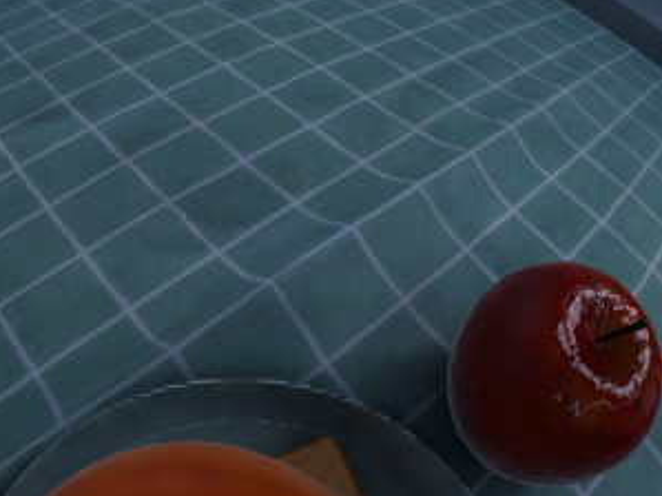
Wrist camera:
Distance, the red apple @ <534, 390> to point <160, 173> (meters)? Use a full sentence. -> The real-world distance between the red apple @ <534, 390> and point <160, 173> is approximately 0.198 meters.
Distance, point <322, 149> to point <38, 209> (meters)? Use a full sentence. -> The real-world distance between point <322, 149> and point <38, 209> is approximately 0.149 meters.
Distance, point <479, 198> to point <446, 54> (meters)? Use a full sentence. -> The real-world distance between point <479, 198> and point <446, 54> is approximately 0.149 meters.
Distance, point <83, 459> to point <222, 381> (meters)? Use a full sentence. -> The real-world distance between point <83, 459> and point <222, 381> is approximately 0.056 meters.
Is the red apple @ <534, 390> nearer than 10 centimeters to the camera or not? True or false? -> false
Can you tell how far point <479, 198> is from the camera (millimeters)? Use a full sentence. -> In camera coordinates, point <479, 198> has a depth of 274 millimeters.
